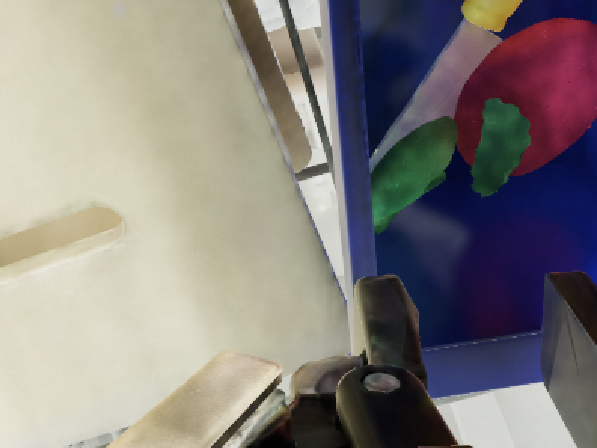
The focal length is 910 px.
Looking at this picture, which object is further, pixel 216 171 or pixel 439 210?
pixel 439 210

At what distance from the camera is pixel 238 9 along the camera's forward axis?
1.029 feet

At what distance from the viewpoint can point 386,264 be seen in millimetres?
342

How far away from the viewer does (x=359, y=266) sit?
220 mm

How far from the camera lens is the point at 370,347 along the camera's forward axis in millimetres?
137

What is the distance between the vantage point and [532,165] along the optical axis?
12.99 inches

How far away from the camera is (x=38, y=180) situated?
226 mm

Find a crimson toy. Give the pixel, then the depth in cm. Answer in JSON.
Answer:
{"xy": [528, 97], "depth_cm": 30.3}

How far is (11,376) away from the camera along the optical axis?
0.873 feet

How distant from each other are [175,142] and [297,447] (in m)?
0.122

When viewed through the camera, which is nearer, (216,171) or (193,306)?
(216,171)

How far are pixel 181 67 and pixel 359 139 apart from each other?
47 millimetres

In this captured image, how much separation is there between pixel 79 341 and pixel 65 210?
0.153 ft

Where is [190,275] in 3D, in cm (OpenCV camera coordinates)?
(-3.0, 1.4, 25.1)

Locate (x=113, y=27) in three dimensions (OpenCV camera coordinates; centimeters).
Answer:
(-4.2, -4.5, 20.4)

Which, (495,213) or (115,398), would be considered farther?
(495,213)

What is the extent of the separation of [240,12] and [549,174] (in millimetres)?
145

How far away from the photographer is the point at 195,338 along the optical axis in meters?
0.266
